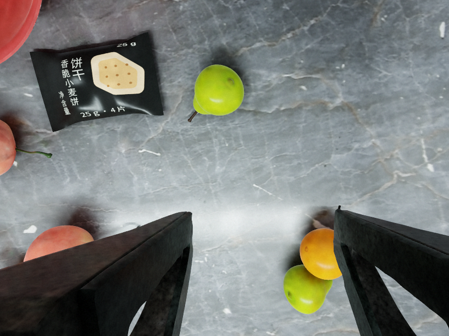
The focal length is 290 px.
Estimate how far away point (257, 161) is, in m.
0.201
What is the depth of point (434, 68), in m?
0.182
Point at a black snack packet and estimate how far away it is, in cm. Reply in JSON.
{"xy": [98, 96], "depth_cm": 18.5}
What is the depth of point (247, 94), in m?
0.192
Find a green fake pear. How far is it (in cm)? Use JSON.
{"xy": [220, 91], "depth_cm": 16.2}
